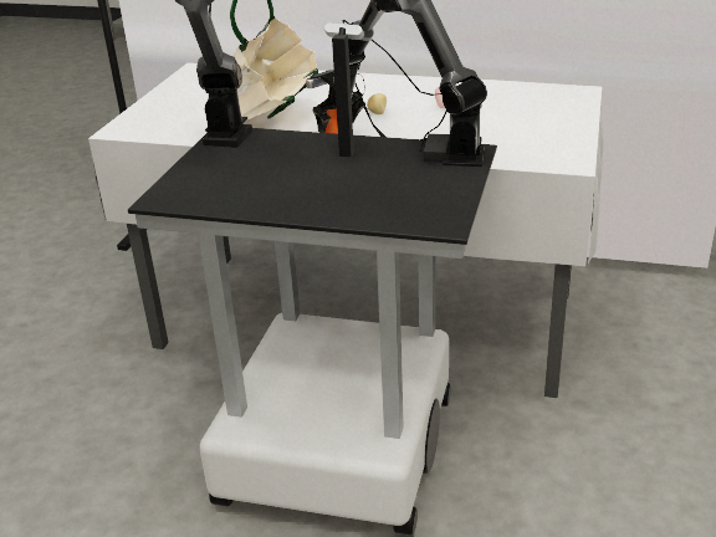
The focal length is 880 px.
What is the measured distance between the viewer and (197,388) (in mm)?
2690

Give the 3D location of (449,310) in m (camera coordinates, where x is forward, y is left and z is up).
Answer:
(2.980, -0.312, -0.142)

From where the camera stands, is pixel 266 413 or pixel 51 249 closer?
pixel 266 413

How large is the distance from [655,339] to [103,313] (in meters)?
1.855

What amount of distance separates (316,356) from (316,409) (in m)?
0.220

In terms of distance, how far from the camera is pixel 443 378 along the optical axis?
7.928 feet

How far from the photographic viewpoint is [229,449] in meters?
2.105

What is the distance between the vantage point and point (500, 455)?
237.3cm

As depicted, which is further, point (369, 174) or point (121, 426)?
point (121, 426)

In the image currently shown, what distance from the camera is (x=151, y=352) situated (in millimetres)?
2859

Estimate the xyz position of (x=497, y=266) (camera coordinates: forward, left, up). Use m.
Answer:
(3.205, -0.515, 0.007)

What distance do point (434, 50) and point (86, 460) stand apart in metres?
1.450

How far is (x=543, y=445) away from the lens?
2.396m

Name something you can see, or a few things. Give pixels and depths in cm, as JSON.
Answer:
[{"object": "beige bag", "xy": [286, 56], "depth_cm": 254.6}]

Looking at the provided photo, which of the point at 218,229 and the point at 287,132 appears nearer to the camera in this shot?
the point at 218,229

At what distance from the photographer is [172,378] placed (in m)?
2.738

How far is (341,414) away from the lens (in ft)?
7.137

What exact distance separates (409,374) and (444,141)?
0.621 m
